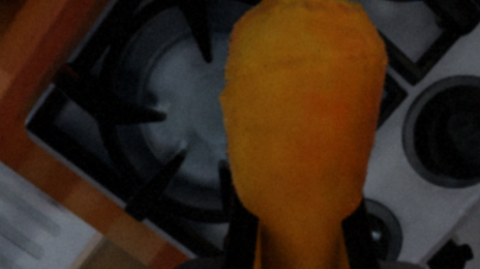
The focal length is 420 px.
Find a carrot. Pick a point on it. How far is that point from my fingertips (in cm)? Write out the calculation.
Where the fingertips would meet: at (298, 208), depth ≈ 12.2 cm
Carrot: at (310, 39), depth ≈ 9.0 cm
Ahead = object depth - fingertip depth = 9.0 - 12.2 = -3.2 cm
Right of the fingertips ≈ 0.2 cm
Down from the fingertips ≈ -4.1 cm
Straight-line distance = √(ahead² + right² + down²) = √((-3.2)² + 0.2² + (-4.1)²) = 5.2 cm
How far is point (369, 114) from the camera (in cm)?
9.9
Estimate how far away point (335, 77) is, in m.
0.091
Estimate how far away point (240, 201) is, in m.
0.107
